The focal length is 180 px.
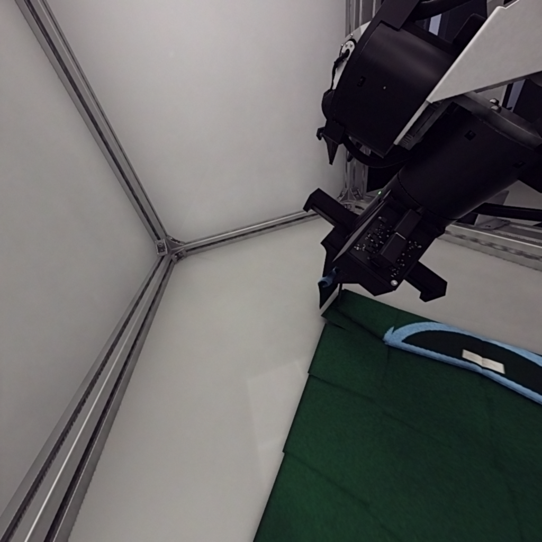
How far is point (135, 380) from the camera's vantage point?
0.284 m

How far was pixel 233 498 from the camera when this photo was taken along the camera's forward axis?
0.165 meters

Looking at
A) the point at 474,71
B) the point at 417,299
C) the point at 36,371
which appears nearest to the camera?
the point at 474,71

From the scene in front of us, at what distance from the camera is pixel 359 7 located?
1.550ft

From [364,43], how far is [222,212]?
60.8 centimetres

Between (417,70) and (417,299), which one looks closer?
(417,70)

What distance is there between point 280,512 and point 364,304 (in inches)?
10.06

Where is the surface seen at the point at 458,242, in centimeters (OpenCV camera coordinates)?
(41.7, -6.3, 40.9)

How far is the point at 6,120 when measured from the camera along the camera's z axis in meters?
0.263

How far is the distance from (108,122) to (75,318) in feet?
1.673

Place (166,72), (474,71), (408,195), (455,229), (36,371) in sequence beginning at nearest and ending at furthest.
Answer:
(474,71), (408,195), (36,371), (455,229), (166,72)

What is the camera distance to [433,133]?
0.401ft

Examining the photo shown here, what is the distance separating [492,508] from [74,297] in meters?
0.506

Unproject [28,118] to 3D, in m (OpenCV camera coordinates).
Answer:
(-0.396, -0.250, 0.300)

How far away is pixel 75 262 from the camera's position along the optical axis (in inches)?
11.96

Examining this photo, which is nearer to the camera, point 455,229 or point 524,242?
point 524,242

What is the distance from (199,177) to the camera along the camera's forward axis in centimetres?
59.1

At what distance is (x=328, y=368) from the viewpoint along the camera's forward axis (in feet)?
0.775

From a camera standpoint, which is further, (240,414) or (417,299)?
(417,299)

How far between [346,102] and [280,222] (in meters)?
0.577

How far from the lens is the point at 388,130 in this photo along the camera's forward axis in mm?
117

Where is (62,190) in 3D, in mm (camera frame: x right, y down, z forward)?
(-365, -141, 321)

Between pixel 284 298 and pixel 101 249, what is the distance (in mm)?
382
